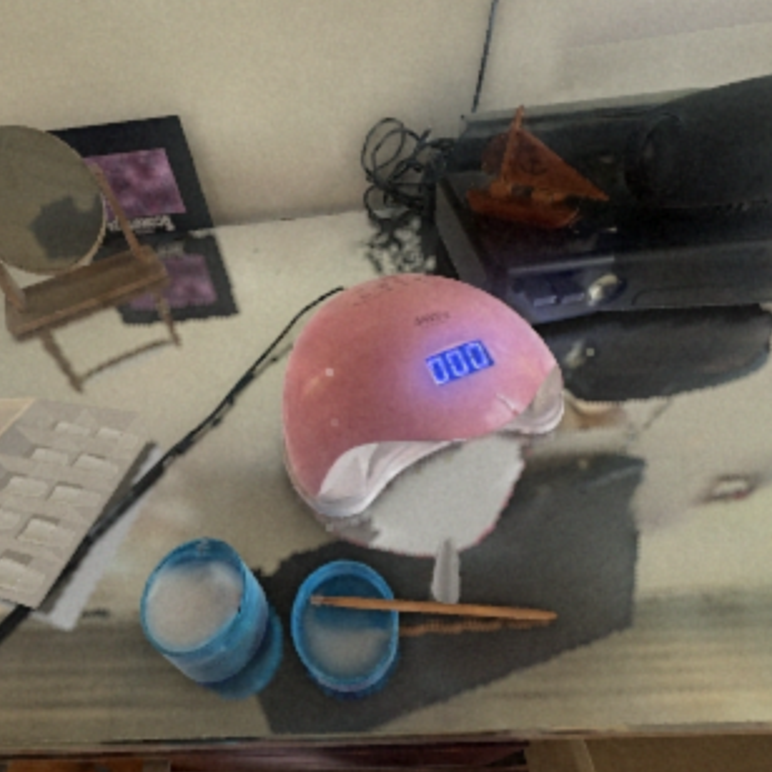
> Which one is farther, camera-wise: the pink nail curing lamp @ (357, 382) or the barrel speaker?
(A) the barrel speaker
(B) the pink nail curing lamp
(A)
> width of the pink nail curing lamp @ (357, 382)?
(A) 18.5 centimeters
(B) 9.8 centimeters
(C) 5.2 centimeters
(A)
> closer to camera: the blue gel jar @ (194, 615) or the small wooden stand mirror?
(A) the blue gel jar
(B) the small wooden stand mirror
(A)
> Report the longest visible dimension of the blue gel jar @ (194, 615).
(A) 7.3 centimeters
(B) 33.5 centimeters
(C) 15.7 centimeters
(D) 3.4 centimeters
(A)
